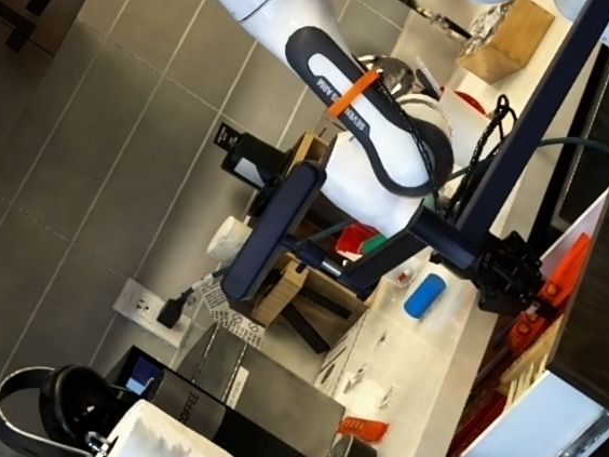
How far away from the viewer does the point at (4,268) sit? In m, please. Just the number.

4.90

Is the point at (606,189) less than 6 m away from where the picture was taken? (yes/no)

yes

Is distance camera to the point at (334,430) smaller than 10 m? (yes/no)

yes

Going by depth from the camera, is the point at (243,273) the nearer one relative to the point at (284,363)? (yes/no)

yes

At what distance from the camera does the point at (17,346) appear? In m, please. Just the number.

4.83

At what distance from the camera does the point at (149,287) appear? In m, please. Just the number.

5.02

